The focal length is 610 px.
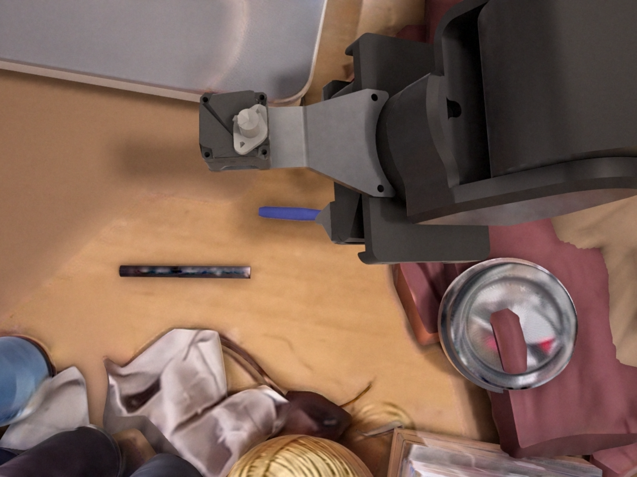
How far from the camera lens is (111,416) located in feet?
1.33

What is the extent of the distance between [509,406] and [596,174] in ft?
0.76

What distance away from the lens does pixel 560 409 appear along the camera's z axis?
37.7 cm

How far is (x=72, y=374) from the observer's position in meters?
0.41

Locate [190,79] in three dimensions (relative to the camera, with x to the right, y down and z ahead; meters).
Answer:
(-0.078, -0.097, 0.370)

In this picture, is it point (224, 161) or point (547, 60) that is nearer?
point (547, 60)

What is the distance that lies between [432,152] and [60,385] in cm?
31.7

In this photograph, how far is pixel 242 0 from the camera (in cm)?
37.5

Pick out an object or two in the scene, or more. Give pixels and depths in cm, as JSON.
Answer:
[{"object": "blue seam ripper", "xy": [273, 212], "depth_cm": 42.5}, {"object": "beige fabric scraps", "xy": [169, 394], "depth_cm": 39.9}]

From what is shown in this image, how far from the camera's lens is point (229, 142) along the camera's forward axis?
22.3cm

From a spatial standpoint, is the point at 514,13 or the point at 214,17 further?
the point at 214,17

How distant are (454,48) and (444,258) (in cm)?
9.3

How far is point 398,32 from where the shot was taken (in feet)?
1.44

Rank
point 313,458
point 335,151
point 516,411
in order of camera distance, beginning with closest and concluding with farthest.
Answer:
point 335,151 < point 313,458 < point 516,411

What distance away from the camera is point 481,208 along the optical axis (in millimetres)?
212

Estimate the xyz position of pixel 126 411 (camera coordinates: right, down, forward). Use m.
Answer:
(-0.126, 0.114, 0.402)

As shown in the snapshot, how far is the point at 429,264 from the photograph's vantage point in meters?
0.41

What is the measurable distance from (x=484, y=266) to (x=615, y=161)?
0.679 ft
